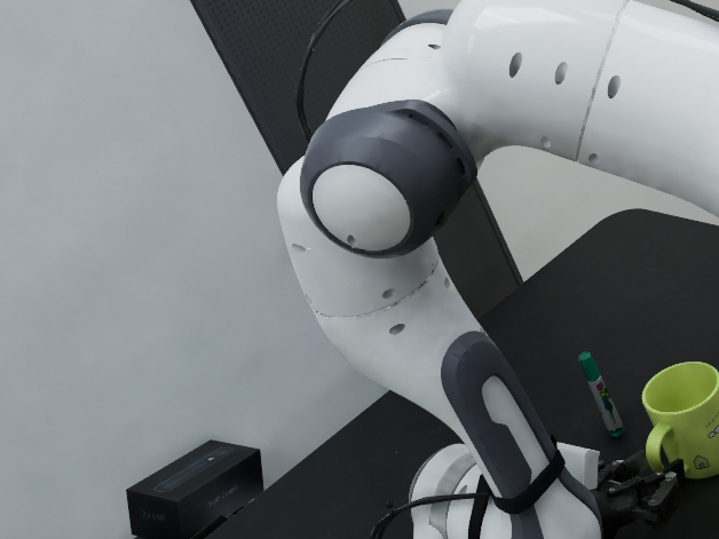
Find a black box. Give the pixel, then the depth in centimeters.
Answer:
[182, 506], 190.4 centimeters

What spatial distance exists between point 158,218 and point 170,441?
36.7 centimetres

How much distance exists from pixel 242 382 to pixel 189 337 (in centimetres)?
12.7

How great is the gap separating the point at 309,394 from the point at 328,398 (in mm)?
38

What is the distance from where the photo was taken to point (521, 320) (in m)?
1.768

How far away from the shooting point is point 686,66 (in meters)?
0.757

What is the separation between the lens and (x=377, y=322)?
3.156 feet

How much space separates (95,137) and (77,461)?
504 mm

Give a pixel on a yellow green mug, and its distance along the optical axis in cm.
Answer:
[695,394], 138.1 cm

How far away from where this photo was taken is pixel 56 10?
1850 mm

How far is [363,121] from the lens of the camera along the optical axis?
81.4 cm

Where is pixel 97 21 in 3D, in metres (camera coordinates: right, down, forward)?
(-0.376, -0.359, 1.880)

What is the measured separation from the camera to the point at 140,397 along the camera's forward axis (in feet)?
6.694

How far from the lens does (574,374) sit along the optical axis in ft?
5.271

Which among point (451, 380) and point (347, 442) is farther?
point (347, 442)

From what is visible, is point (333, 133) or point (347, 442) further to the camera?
point (347, 442)

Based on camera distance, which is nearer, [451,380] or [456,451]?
[451,380]

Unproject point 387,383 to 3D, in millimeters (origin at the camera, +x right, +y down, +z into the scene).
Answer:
(22, 90, 999)

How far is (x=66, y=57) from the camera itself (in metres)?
1.871
